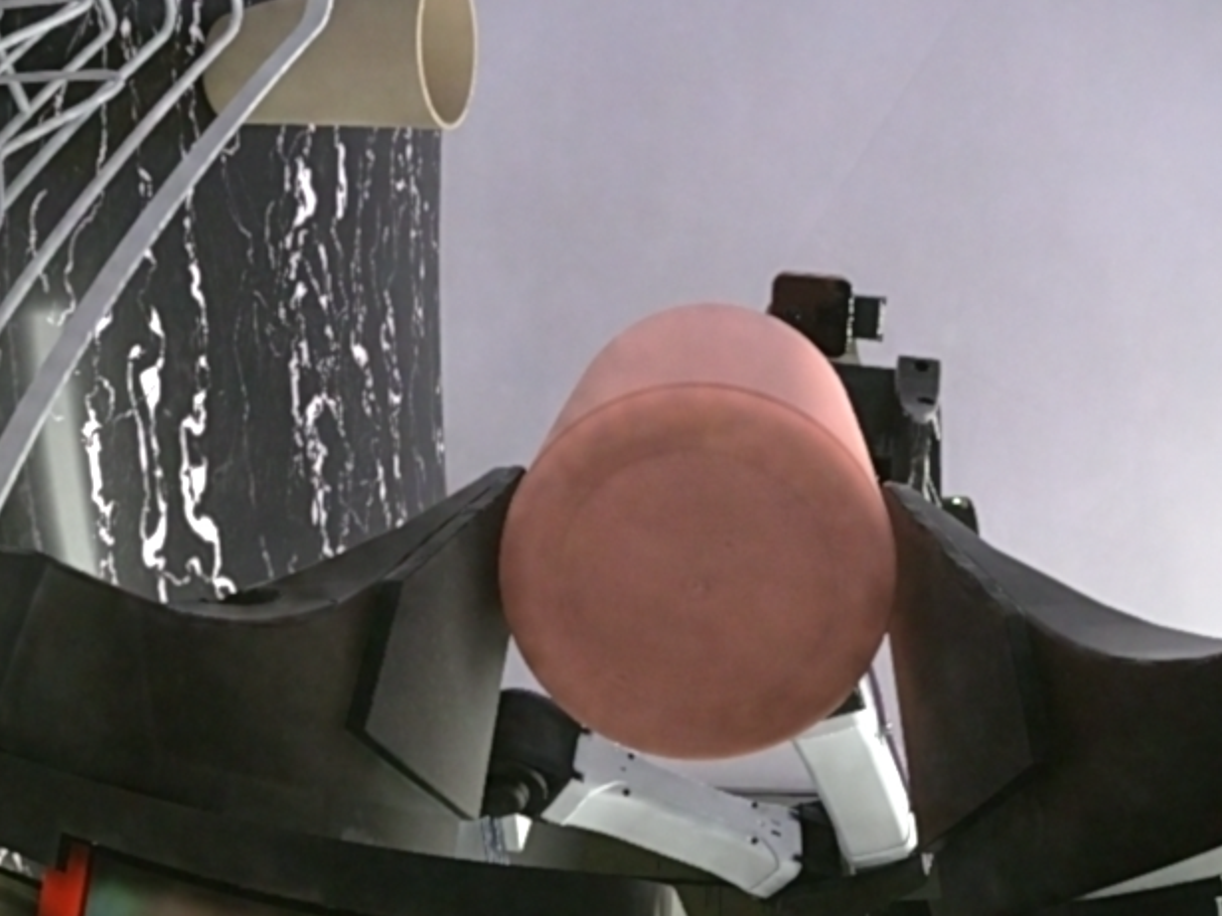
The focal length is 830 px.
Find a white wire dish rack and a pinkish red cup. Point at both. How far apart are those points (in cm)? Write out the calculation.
White wire dish rack: pixel (36, 408), depth ≈ 14.1 cm
Pinkish red cup: pixel (732, 612), depth ≈ 12.2 cm
Offset in the image plane ≈ 15.6 cm
Depth offset = 14.1 − 12.2 = 1.9 cm
Straight-line distance = √(offset in the image plane² + depth offset²) = √(15.6² + 1.9²) = 15.7 cm
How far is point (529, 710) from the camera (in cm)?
55.4
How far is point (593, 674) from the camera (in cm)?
12.4
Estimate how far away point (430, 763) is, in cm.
10.1
